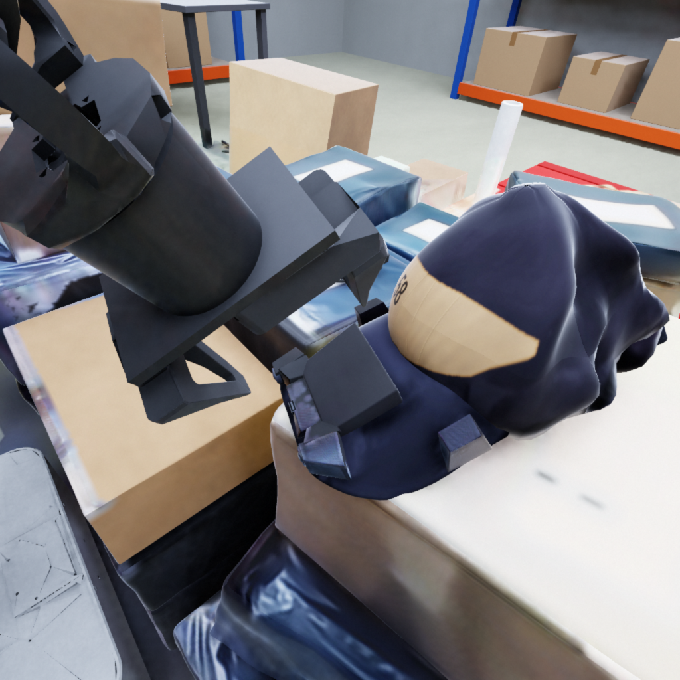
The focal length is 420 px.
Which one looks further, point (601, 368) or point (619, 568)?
point (601, 368)

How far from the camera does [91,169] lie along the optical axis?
95 millimetres

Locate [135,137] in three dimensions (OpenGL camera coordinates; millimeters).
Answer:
(-54, 54, -111)

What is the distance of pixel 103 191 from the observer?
104 mm

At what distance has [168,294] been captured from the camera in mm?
154

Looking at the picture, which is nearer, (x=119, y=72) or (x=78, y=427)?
(x=119, y=72)

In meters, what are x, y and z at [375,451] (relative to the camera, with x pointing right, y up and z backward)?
(0.024, -0.077, -0.290)

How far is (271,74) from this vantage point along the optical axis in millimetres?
1768

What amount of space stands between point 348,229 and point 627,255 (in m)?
0.23

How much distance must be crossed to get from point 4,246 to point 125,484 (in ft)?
1.43

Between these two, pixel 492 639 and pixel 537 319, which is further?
pixel 492 639

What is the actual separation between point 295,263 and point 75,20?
0.57 meters

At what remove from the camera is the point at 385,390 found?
0.947 feet

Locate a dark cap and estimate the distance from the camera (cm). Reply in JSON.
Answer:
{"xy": [445, 368], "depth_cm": 28.5}

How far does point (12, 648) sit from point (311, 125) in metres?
1.73

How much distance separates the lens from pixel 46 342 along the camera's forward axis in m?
0.52

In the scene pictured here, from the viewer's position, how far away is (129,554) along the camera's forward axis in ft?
1.46

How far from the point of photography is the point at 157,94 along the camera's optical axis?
119 millimetres
